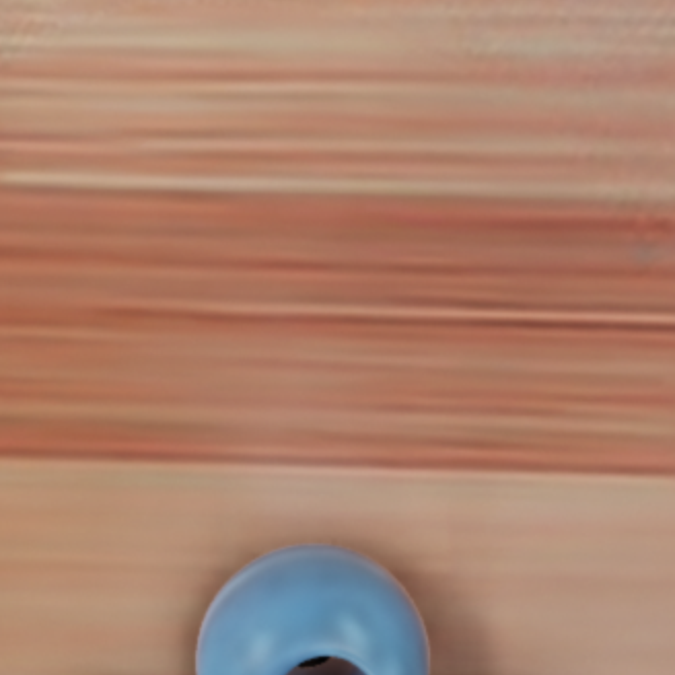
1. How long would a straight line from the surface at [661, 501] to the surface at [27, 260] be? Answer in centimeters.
7.8 cm.
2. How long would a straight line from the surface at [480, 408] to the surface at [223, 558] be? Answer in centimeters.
3.5 cm.
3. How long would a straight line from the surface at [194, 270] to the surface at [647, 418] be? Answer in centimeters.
5.4 cm.
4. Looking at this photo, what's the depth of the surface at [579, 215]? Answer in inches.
2.7 in.
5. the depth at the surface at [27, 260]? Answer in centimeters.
6.8 cm.
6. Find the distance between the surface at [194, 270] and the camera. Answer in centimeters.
6.9 cm.
